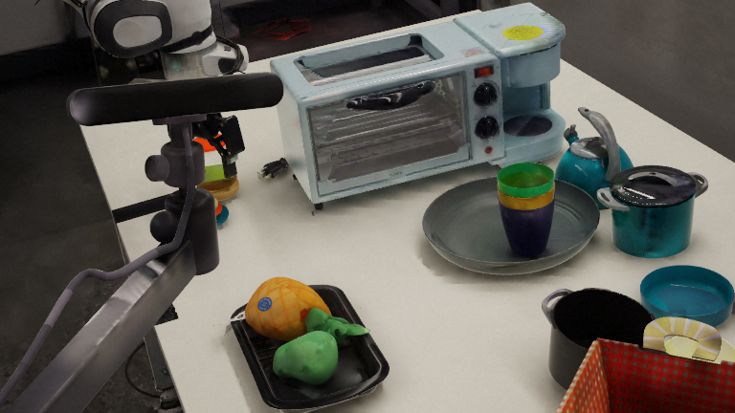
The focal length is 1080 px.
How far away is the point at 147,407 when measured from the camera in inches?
99.98

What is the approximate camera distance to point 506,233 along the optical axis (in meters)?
1.482

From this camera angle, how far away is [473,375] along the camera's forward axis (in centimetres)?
128.1

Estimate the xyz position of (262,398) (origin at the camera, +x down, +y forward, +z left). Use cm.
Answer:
(22.1, 124.2, 12.1)

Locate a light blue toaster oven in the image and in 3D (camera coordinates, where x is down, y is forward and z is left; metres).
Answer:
(466,100), at (-0.161, 1.640, -0.151)

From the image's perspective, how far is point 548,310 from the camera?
1235 millimetres

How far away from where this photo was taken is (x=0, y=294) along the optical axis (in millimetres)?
3066

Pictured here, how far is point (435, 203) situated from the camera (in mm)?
1593

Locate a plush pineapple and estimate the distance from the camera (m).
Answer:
[304,314], 1.341 m

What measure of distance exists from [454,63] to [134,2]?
1.558 ft

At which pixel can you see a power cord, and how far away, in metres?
(267, 169), 1.795 metres

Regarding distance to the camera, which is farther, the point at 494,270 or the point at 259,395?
the point at 494,270

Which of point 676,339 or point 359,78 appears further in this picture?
point 359,78

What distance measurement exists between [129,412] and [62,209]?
1.156m

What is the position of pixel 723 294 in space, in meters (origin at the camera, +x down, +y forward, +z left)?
(0.112, 1.359, -0.448)

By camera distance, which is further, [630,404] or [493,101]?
[493,101]

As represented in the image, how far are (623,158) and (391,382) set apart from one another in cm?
54.3

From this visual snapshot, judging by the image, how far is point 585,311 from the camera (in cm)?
126.9

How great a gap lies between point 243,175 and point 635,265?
693mm

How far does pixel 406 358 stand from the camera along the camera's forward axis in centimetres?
132.5
